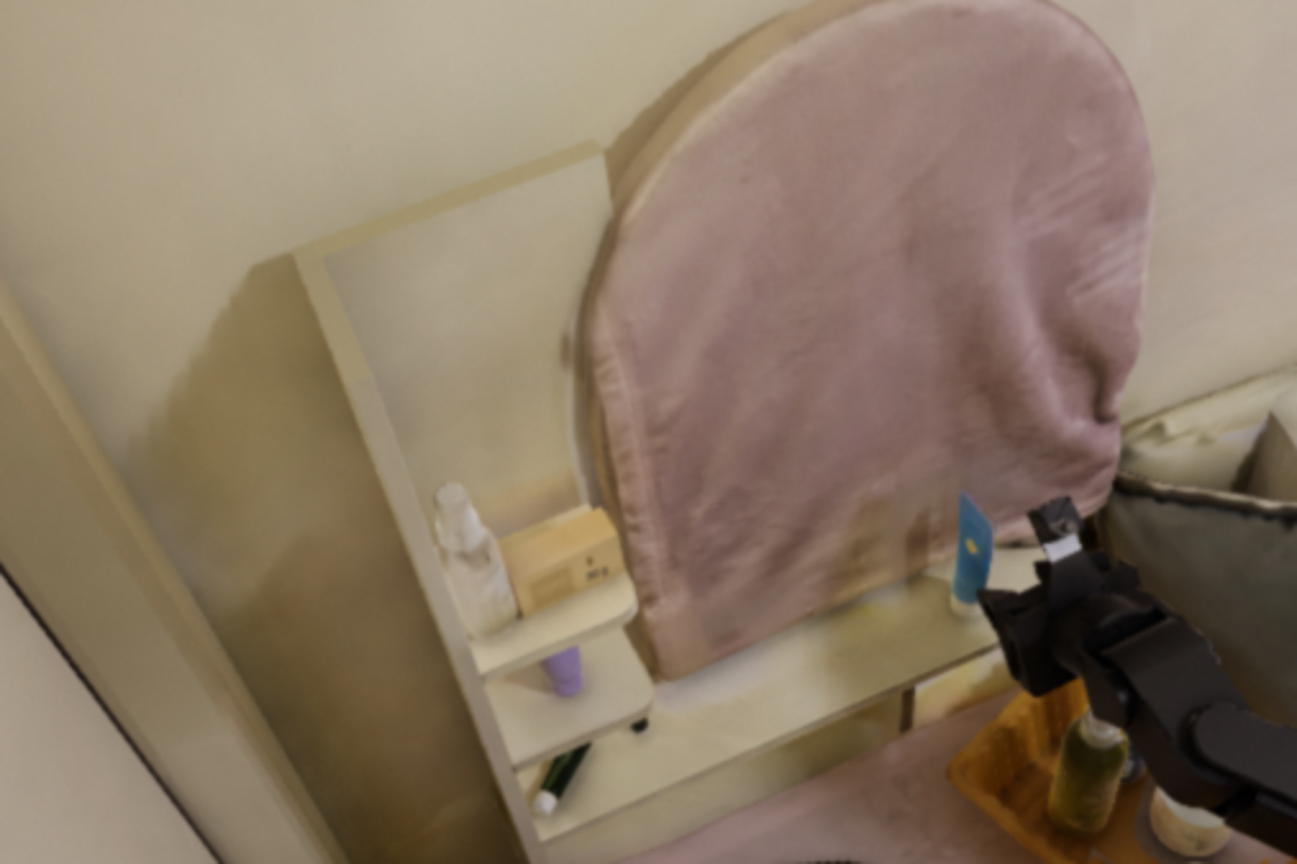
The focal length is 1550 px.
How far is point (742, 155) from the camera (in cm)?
88.1
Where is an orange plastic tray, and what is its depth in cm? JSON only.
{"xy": [1013, 752], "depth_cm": 126.6}
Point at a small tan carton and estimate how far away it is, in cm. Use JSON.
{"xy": [570, 562], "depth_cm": 100.3}
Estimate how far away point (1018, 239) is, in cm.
103.2
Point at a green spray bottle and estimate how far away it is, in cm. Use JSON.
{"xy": [1085, 796], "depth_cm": 118.5}
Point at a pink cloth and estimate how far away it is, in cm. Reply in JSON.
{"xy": [754, 301], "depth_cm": 97.2}
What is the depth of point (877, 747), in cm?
131.4
